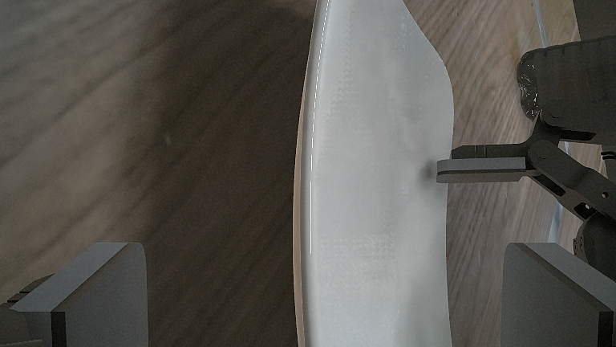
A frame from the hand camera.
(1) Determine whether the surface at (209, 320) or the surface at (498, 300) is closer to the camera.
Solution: the surface at (209, 320)
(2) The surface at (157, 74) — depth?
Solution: around 0.19m
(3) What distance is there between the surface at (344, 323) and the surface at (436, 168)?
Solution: around 0.13m
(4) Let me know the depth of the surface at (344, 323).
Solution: around 0.22m
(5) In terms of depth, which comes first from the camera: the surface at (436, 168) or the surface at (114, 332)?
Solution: the surface at (114, 332)
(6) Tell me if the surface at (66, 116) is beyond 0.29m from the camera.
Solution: no
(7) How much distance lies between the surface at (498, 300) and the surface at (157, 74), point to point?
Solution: around 0.31m
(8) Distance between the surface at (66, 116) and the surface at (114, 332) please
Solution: around 0.08m
